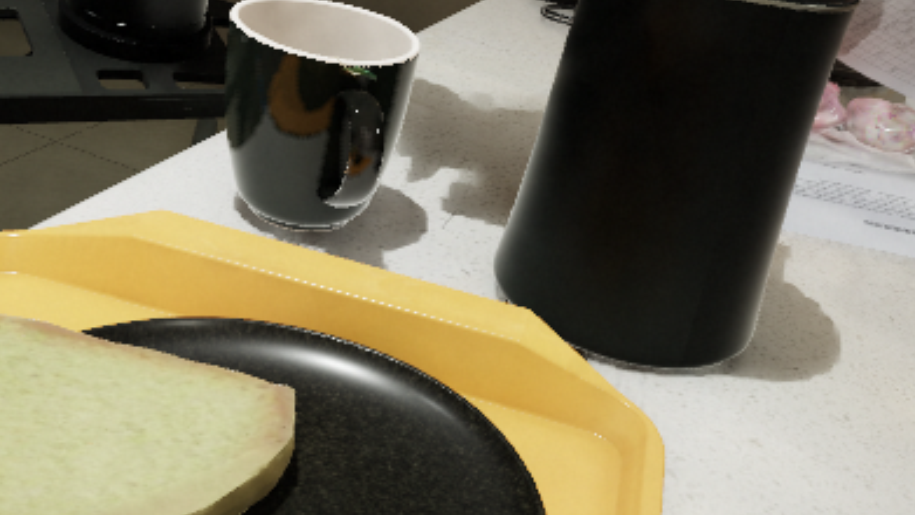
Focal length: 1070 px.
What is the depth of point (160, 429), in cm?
33.0
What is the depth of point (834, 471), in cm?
45.8
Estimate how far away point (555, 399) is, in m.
0.44
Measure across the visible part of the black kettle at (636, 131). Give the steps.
Actual size ≈ 11.8 cm
Opposite edges: (546, 103), (795, 181)
Size in pixels = √((795 - 546)² + (181 - 103)²) = 261 px
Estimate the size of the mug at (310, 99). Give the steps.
Actual size ≈ 12.1 cm
Opposite edges: (285, 229), (330, 2)
Size in pixels = √((330 - 285)² + (229 - 2)²) = 231 px
